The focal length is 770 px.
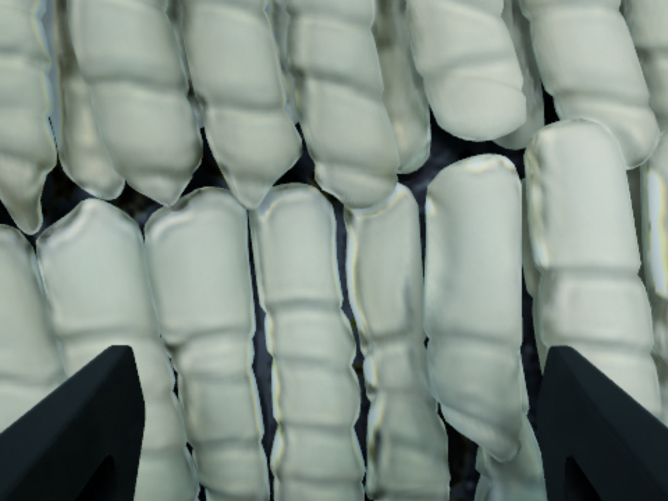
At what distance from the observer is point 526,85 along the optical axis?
0.188 meters

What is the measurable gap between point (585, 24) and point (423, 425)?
9.8cm

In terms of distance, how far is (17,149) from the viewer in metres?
0.172

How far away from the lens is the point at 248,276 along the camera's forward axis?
0.189m

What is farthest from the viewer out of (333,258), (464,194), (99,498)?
(333,258)

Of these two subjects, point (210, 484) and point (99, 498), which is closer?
point (99, 498)

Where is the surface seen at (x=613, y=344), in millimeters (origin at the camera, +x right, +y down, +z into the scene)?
(59, 20, 161)

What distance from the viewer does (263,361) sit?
0.645 feet

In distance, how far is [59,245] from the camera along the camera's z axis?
180 mm

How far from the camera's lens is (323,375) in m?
0.181

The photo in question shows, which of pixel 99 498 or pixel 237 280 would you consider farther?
pixel 237 280

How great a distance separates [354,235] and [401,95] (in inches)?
1.42

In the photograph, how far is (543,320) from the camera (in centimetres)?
16.9

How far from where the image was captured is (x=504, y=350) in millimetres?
165

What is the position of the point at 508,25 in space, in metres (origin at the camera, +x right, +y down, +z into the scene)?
(0.043, -0.055, 0.188)

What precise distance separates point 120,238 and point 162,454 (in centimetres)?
5.1

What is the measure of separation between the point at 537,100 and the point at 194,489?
125mm
